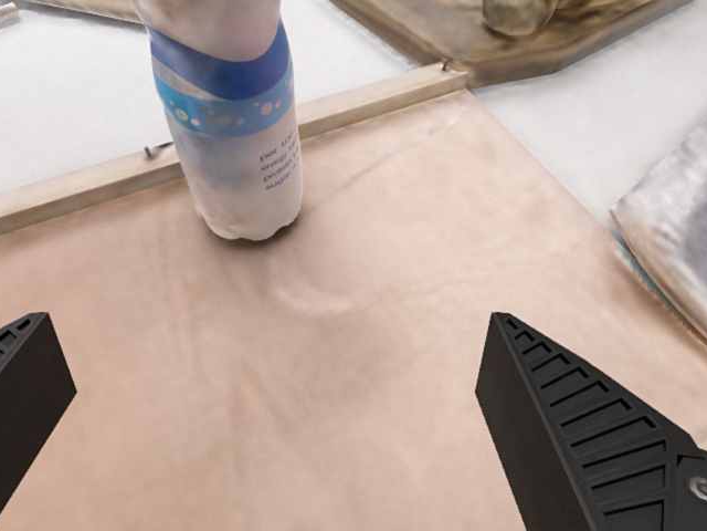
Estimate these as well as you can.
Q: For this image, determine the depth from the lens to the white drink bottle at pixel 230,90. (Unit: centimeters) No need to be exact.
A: approx. 20 centimeters
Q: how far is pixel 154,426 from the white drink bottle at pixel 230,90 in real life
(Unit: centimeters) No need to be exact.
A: approx. 15 centimeters
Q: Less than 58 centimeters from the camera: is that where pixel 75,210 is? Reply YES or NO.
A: YES
